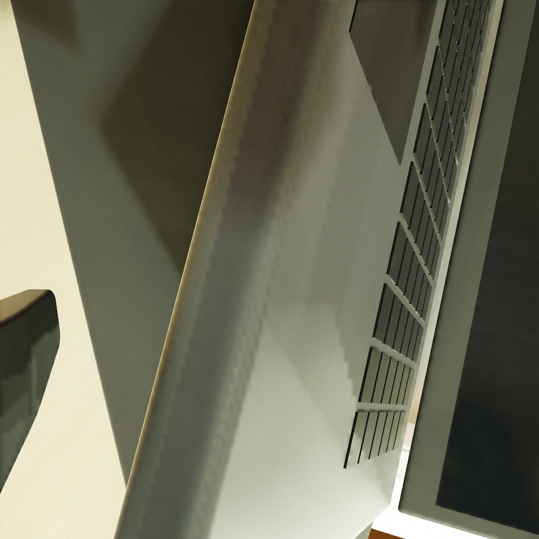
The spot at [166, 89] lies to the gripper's left.
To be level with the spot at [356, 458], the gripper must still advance 5.5 cm.
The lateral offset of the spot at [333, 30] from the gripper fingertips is 0.3 cm to the right.
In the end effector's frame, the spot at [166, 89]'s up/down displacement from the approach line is 2.9 cm up.
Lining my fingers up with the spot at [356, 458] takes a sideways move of 1.8 cm to the right.
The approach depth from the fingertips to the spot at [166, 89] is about 7.2 cm.
